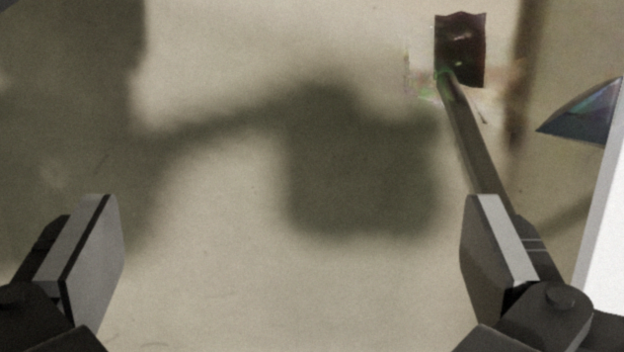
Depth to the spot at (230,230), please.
Approximately 1431 mm.

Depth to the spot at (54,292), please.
Approximately 132 mm.

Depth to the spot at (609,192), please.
Approximately 516 mm.

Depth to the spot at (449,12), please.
Approximately 1212 mm.

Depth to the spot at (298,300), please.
Approximately 1524 mm.

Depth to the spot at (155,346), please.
Approximately 1585 mm.

